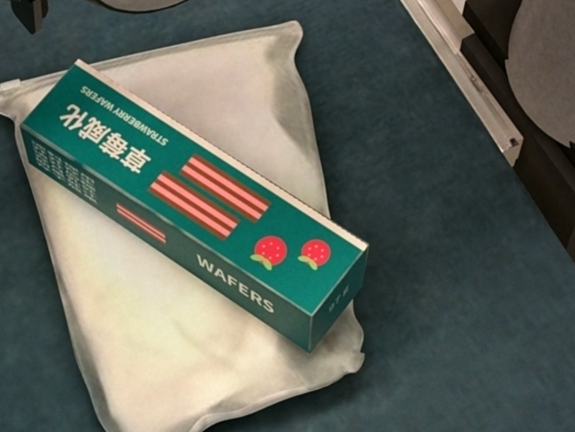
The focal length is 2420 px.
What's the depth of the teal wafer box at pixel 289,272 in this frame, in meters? 1.39
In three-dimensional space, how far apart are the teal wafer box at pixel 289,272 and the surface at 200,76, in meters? 0.19
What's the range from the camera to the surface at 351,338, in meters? 1.45
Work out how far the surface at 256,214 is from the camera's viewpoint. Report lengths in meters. 1.41
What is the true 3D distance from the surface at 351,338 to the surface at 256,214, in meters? 0.10
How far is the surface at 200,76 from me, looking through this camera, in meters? 1.53
